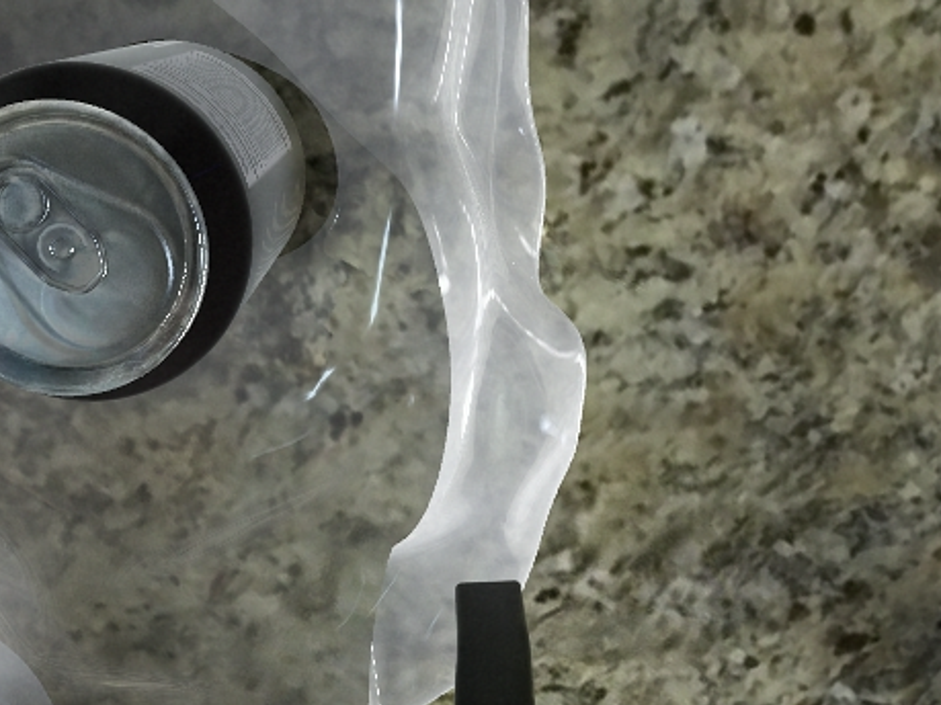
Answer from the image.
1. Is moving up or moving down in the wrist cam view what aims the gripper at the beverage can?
up
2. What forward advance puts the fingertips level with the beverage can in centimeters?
11.0 cm
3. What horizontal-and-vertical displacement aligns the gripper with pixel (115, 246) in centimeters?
left by 9.7 cm, up by 2.7 cm
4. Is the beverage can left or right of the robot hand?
left
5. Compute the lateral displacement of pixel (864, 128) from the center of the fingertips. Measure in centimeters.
right by 7.0 cm
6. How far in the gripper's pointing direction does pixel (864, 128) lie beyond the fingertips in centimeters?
22.9 cm
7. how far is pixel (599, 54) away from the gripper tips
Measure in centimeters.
23.6 cm
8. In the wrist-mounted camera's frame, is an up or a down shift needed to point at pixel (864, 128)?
up
